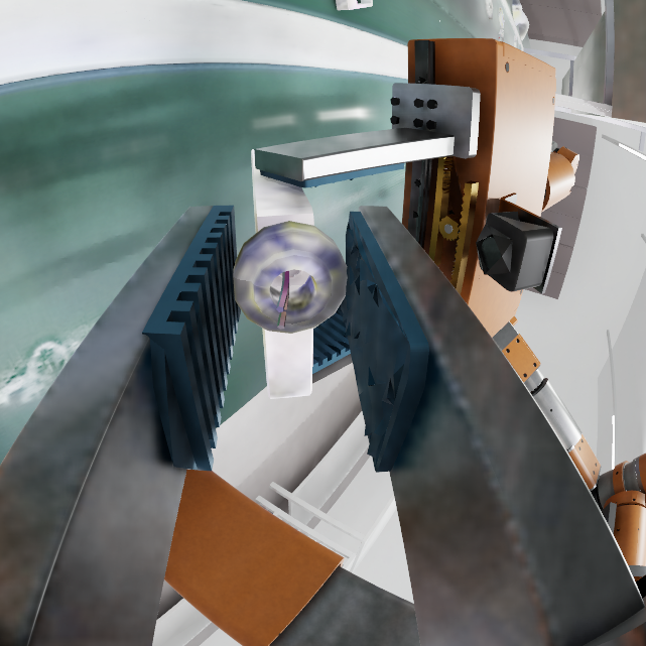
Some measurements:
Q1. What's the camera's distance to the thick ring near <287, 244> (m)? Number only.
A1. 0.065

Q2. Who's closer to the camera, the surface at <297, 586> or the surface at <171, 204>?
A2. surface at <171, 204>

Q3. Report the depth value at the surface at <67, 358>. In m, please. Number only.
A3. 0.176

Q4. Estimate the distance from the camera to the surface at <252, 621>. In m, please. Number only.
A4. 0.277

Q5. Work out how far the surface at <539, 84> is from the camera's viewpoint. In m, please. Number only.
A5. 0.135

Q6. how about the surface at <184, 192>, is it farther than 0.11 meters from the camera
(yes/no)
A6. Yes.

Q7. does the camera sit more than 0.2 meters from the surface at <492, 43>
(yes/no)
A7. No.

